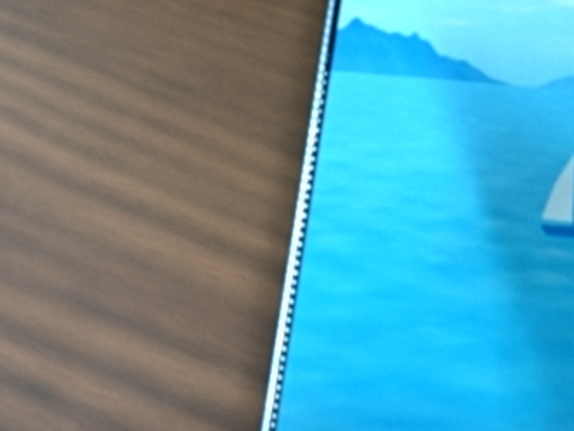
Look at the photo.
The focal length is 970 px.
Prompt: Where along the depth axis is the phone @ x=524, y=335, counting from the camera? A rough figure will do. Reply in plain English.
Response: The distance from the camera to the phone @ x=524, y=335 is 6 inches.

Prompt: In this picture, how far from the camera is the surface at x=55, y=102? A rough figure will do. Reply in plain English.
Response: In this image, the depth of the surface at x=55, y=102 is roughly 8 inches.

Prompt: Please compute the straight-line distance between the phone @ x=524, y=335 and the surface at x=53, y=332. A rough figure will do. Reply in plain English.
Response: The distance from the phone @ x=524, y=335 to the surface at x=53, y=332 is 3 inches.

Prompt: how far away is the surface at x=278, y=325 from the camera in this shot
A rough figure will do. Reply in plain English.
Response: From the viewpoint of this photo, the surface at x=278, y=325 is 7 inches away.

